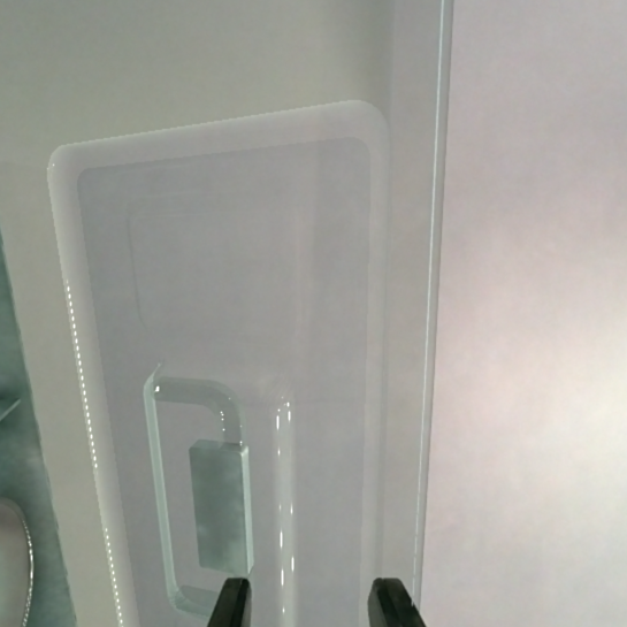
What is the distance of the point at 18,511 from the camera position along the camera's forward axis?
5.35 inches

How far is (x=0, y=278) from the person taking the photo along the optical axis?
13.1 cm

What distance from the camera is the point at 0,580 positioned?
0.136 metres

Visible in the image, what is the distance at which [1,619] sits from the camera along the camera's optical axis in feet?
0.424

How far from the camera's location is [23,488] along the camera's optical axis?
0.141 meters

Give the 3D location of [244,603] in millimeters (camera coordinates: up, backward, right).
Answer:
(-62, -76, -15)

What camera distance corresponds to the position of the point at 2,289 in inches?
5.17

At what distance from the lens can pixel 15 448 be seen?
0.139 meters

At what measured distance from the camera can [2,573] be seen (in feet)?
0.449

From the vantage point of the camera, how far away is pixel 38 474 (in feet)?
0.468
